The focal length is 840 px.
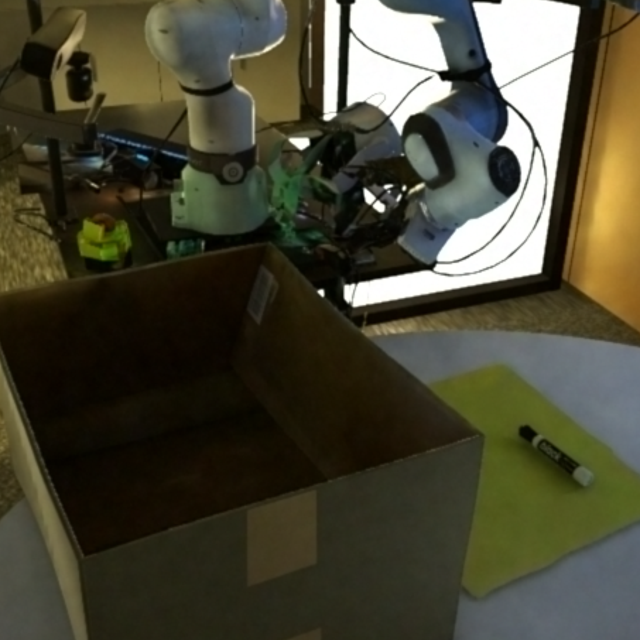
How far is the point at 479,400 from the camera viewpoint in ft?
4.043

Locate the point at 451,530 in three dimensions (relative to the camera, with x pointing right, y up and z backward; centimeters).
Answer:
(11.9, -19.0, -77.4)

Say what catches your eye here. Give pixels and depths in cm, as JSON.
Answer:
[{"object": "cardboard box", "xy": [280, 537], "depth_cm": 68.2}, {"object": "yellow-green faceted block", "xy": [93, 240], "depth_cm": 135.8}]

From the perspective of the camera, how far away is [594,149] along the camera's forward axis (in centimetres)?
289.2

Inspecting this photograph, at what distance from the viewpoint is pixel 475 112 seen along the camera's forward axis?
47.08 inches

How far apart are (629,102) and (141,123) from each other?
156.0 cm

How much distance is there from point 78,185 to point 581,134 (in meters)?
1.793

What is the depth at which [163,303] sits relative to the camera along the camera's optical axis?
105.2 centimetres

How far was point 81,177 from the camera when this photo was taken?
5.629 feet

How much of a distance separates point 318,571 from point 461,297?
2.309 m

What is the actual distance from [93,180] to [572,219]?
1919mm

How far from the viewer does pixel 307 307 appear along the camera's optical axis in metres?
0.982

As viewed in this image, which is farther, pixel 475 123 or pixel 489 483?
pixel 475 123

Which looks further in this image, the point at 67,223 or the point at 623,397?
the point at 67,223

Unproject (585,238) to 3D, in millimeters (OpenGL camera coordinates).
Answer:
(948, 294, -3023)

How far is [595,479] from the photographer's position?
108.3 cm

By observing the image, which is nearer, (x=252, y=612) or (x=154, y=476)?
(x=252, y=612)

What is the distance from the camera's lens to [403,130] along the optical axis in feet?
3.945
